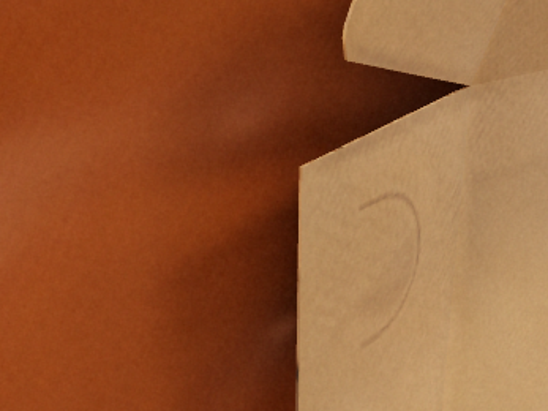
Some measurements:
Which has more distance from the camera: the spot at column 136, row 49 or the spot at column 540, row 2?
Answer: the spot at column 540, row 2
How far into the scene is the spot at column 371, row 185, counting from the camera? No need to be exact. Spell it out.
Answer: twelve centimetres
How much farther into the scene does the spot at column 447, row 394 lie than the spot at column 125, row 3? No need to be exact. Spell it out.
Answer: five centimetres
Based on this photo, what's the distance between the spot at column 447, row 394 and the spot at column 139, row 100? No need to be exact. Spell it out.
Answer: seven centimetres
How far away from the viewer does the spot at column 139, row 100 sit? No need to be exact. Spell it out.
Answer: eleven centimetres
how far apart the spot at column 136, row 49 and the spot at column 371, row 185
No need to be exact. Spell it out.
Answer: three centimetres
